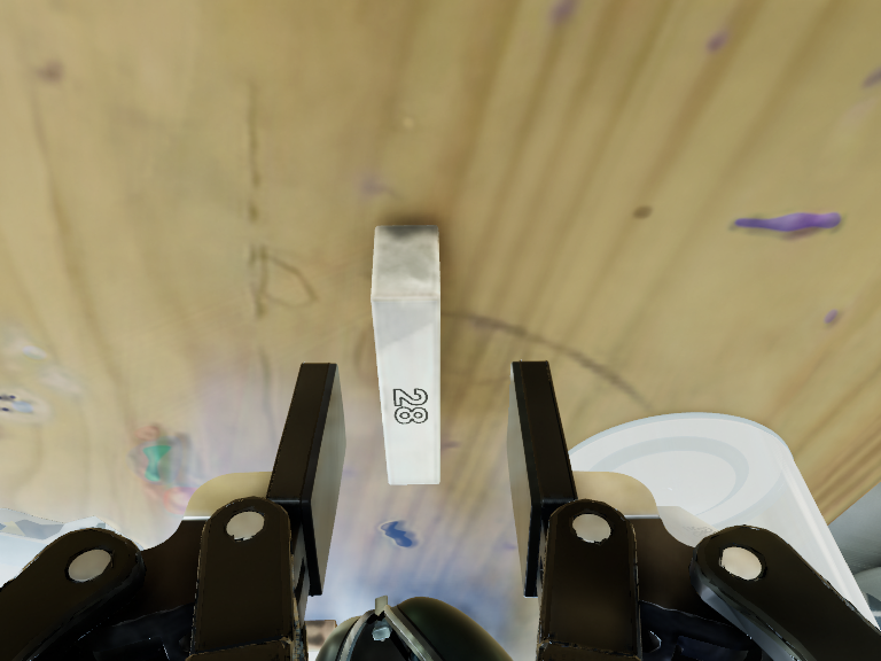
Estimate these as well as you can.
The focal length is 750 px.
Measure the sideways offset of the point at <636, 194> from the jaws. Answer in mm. 47 millimetres to the right
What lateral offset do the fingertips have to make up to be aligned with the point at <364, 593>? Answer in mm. 30 millimetres to the left
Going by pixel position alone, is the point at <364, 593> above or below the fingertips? below
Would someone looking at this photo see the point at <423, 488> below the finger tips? yes
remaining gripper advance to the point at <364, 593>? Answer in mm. 99 millimetres
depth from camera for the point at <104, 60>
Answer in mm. 144 millimetres
